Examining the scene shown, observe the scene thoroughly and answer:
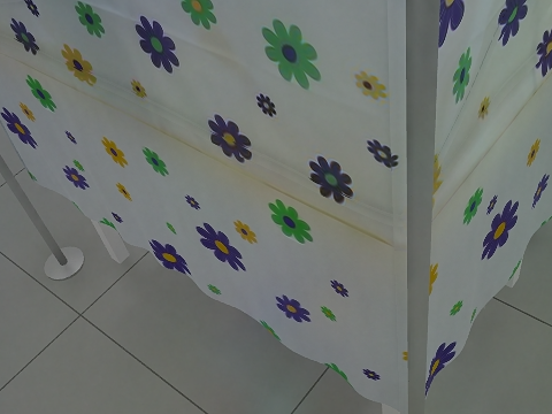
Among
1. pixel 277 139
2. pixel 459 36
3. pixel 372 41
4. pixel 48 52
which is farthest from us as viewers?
pixel 48 52

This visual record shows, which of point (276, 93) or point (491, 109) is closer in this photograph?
point (276, 93)

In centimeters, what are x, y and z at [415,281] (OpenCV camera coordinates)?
(13.7, 7.3, 64.1)

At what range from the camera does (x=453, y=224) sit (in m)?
0.82

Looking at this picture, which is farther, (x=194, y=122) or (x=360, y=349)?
(x=360, y=349)

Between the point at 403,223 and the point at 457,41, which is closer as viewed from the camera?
the point at 457,41

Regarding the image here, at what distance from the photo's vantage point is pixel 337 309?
92.4 centimetres

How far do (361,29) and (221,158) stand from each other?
35.3cm

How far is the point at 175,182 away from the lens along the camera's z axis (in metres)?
1.00

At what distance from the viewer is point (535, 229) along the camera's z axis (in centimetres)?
121.5

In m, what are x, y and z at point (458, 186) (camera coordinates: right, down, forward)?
(0.215, -0.024, 0.772)

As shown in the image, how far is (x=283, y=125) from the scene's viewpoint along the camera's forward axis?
2.358 feet

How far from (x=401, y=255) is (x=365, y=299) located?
13.8cm

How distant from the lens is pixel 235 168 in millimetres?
846

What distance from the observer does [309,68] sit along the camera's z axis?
0.62m

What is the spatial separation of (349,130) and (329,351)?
0.51m

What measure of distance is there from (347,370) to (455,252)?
0.29 meters

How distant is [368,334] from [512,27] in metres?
0.43

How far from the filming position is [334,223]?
30.56 inches

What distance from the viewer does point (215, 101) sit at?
779mm

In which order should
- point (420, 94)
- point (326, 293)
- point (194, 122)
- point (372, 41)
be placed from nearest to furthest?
point (420, 94) < point (372, 41) < point (194, 122) < point (326, 293)

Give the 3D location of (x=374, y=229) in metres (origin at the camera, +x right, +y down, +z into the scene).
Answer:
(0.109, 0.025, 0.729)

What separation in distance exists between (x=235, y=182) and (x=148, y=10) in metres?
0.24
